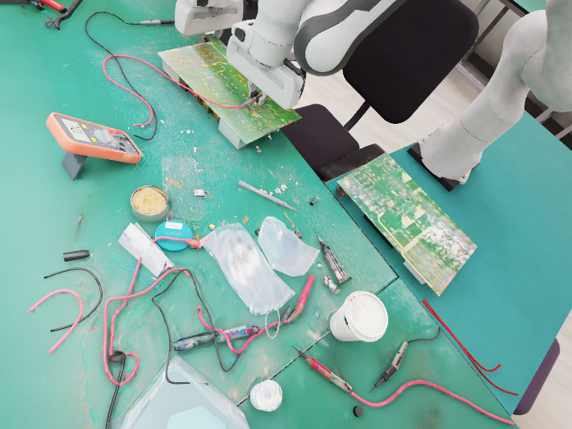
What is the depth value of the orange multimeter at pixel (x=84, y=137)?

51.5 cm.

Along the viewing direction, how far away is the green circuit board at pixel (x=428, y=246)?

70.4 cm.

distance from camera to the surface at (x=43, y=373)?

40.6 cm.

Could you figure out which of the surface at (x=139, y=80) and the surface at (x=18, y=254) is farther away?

The surface at (x=139, y=80).

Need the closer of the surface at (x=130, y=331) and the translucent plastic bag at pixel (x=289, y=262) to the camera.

The surface at (x=130, y=331).

